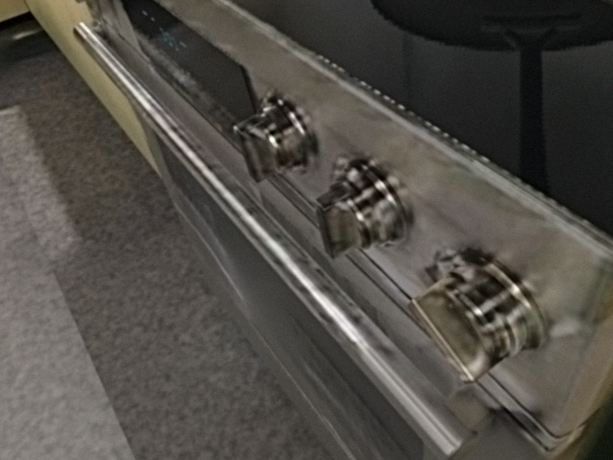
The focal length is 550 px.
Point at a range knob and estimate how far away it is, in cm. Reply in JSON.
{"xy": [476, 329], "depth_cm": 22.5}
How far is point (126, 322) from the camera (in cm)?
127.1
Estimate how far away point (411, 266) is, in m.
0.302
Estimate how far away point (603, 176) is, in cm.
18.7
